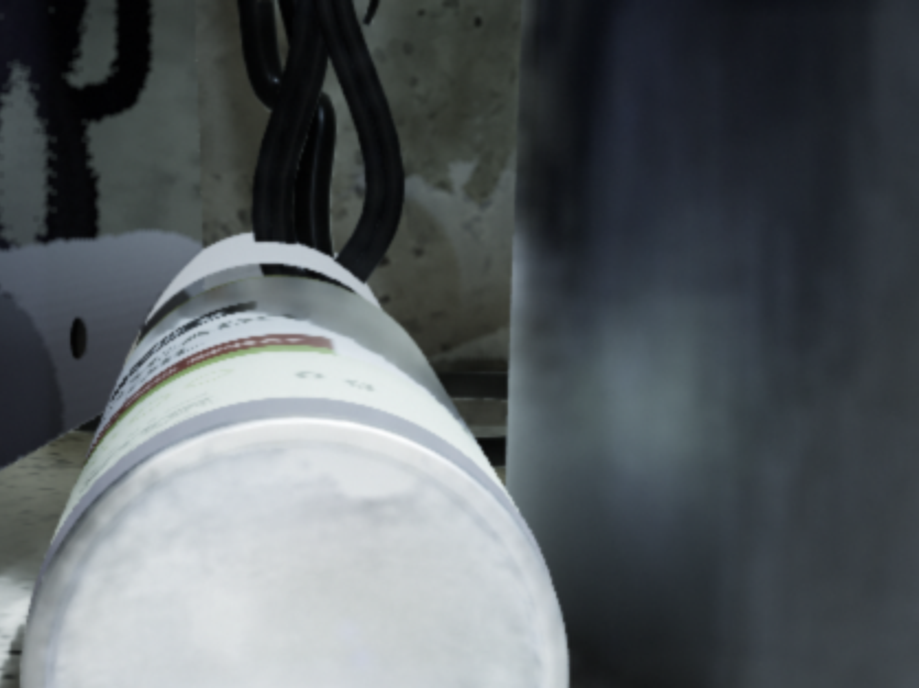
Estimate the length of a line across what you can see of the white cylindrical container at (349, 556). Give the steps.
True size ≈ 4.7 cm
Opposite edges: (46, 556), (542, 556)
Size in pixels = 542 - 46 = 496 px
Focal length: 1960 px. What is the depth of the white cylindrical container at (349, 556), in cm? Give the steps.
Distance = focal length * true size / size in pixels = 1960 * 4.7 / 496 = 18.6 cm
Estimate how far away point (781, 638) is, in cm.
18.5
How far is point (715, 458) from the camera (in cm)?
18.9
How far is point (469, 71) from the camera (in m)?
0.45
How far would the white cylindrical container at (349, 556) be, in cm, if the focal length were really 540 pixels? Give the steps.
Distance = focal length * true size / size in pixels = 540 * 4.7 / 496 = 5.1 cm
